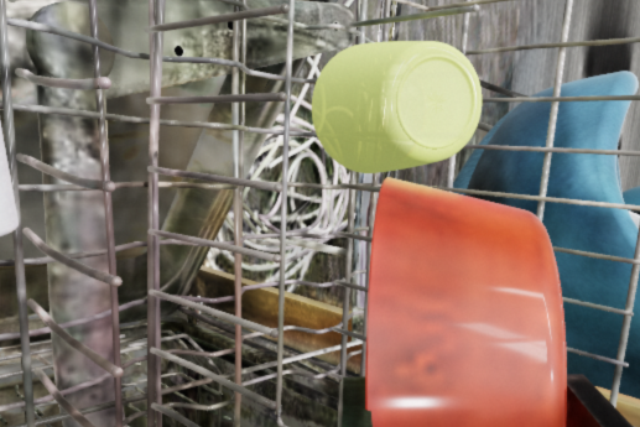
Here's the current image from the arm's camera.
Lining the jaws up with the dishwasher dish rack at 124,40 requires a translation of 140 millimetres left and 114 millimetres up.
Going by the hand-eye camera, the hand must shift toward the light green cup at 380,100 up.
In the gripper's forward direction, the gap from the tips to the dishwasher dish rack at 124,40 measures 181 millimetres.
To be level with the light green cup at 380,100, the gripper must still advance 161 millimetres.
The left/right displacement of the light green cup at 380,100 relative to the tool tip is 12 millimetres left.
